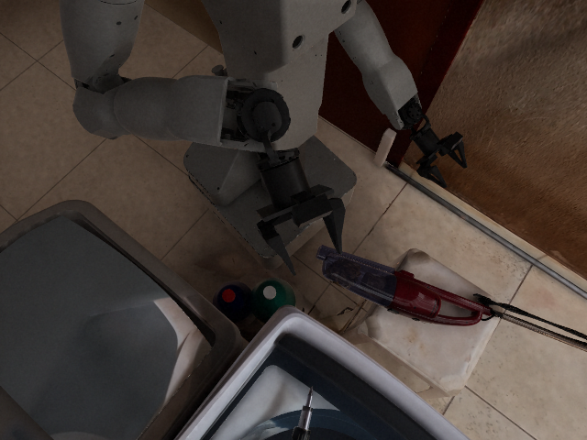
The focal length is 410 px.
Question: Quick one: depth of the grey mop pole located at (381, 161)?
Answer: 1838 millimetres or so.

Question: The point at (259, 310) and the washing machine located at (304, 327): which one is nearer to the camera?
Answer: The closer one is the washing machine located at (304, 327).

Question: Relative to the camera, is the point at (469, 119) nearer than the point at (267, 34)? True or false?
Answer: False.

